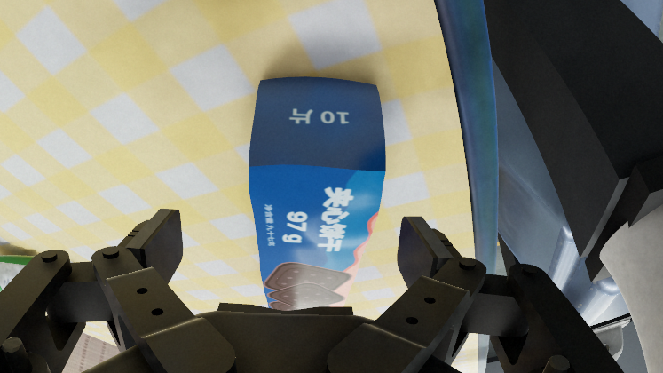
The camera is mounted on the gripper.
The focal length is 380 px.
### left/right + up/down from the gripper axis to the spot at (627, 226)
Adjust 253 millimeters right and 36 millimeters down.

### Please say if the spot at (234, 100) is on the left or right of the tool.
For the spot at (234, 100), it's left.

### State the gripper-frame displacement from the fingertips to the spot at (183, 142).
56 millimeters left, 26 millimeters up and 49 millimeters forward in the gripper frame.

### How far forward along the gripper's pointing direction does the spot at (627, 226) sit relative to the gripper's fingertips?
57 millimeters in the pointing direction.

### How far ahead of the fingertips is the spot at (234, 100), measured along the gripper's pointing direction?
Still 31 millimeters.

